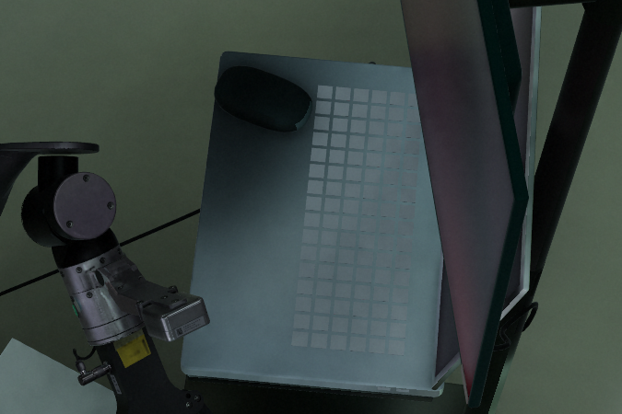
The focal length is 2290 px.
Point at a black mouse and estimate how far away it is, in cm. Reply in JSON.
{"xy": [251, 105], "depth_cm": 228.5}
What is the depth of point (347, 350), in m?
2.18
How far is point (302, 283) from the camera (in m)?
2.21
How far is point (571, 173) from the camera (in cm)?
211.9
